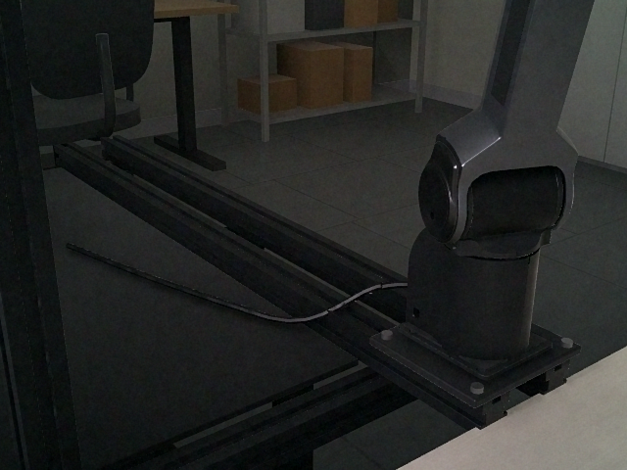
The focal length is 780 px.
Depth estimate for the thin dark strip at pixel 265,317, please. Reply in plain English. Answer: Measured from the camera, the thin dark strip at pixel 265,317 is 27.8 in away.
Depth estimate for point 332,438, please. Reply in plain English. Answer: Measured from the camera, point 332,438 is 23.8 in away.
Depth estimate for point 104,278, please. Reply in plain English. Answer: Measured from the camera, point 104,278 is 31.1 in away.
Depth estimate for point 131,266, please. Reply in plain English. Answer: Measured from the camera, point 131,266 is 32.2 in away.
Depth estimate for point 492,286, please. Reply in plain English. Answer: Measured from the camera, point 492,286 is 21.6 in away.
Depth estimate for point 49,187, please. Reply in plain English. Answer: Measured from the camera, point 49,187 is 41.4 in away.
